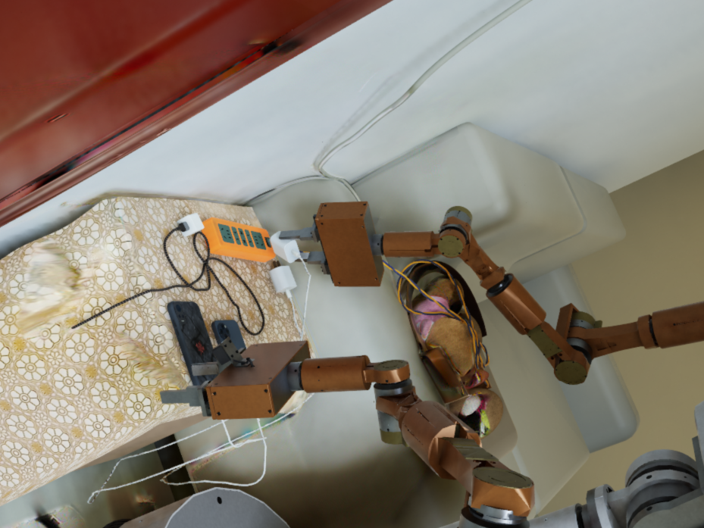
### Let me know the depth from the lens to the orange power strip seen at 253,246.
1.73 m

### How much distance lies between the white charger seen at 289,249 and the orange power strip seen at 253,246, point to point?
0.08 m

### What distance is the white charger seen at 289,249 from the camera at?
1.68 m

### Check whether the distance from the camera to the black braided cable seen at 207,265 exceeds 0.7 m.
yes

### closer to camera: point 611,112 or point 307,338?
point 307,338

